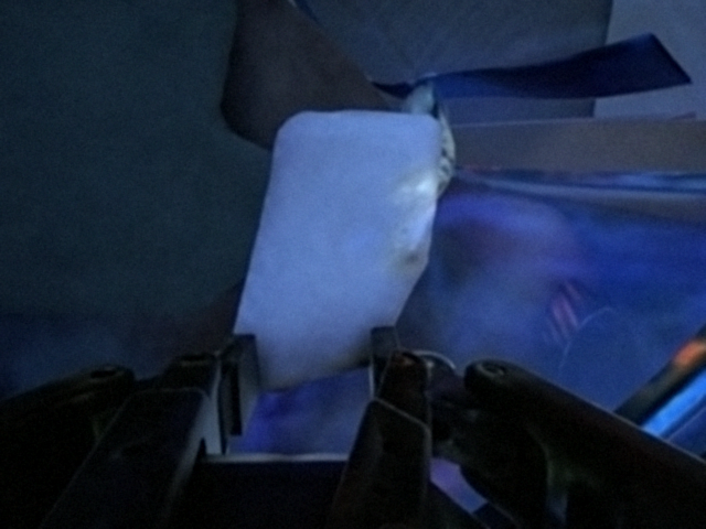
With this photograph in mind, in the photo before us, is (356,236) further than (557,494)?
Yes

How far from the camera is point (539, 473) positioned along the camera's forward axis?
3.03 inches

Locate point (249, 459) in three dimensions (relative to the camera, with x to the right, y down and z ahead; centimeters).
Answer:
(-1.7, 3.3, 6.3)

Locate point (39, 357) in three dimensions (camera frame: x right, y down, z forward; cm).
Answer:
(-17.3, 5.2, 20.8)

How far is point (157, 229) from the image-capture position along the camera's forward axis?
20.4cm

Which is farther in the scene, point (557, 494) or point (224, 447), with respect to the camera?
point (224, 447)

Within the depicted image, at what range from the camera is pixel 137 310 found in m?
0.22

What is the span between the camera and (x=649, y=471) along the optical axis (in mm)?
53

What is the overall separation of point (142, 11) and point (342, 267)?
0.533 feet

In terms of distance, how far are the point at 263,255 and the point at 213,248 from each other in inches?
4.95

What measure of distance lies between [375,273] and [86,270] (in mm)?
173

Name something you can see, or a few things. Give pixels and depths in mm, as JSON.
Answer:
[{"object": "white rounded block", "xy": [324, 274], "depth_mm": 111}]

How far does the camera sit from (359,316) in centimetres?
11.7

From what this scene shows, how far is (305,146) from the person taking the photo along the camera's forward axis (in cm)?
9.9

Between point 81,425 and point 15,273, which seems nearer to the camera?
point 81,425

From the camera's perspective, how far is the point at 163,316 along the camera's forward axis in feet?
0.76

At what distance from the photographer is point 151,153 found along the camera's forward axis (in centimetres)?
18.8

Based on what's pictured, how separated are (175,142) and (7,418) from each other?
0.511 feet
